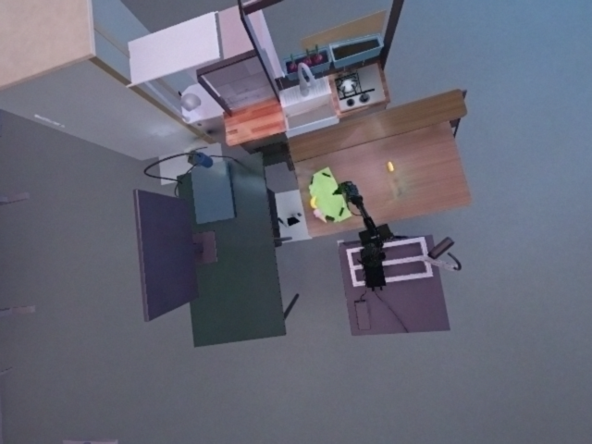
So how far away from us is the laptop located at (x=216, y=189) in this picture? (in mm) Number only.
1308
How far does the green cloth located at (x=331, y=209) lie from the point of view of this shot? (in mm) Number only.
1116
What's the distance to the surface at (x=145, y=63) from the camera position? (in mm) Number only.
1223
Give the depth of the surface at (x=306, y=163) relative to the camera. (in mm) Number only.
1154
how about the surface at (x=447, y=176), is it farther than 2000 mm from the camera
no
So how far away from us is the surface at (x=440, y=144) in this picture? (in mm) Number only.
1034
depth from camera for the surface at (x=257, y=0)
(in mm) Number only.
817
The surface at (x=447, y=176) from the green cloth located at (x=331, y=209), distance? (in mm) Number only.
572
